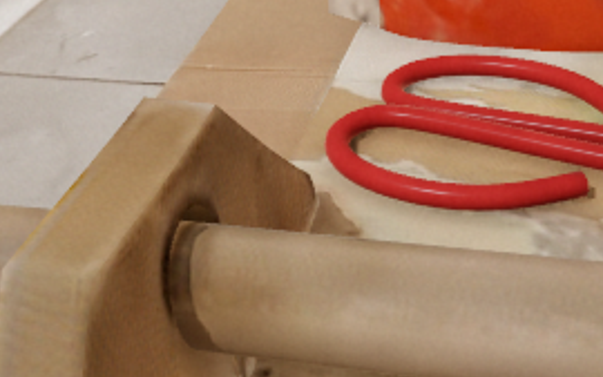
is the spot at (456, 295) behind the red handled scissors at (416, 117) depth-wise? No.
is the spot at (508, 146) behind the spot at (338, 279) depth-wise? Yes.
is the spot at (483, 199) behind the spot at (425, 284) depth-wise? Yes.
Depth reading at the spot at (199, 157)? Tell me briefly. Somewhere near 9.6 inches.
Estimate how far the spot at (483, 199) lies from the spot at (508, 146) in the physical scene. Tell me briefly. 1.7 inches
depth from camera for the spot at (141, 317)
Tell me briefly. 8.4 inches from the camera.
